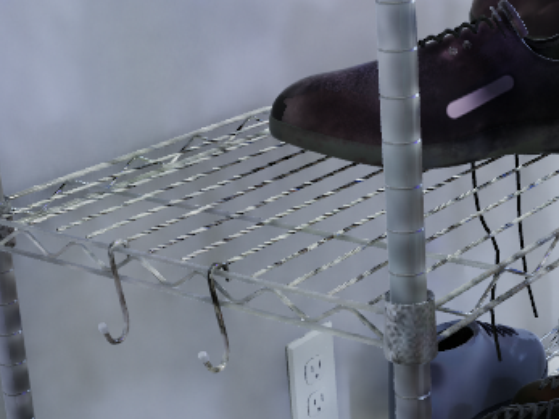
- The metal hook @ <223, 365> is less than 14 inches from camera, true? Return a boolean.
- False
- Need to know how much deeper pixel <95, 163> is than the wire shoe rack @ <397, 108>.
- 16.1 inches
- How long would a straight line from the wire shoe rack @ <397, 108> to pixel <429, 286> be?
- 34.4 inches
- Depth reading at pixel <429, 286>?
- 60.8 inches
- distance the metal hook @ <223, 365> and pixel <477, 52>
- 13.0 inches
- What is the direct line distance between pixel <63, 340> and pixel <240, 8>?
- 13.8 inches
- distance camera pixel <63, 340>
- 43.2 inches
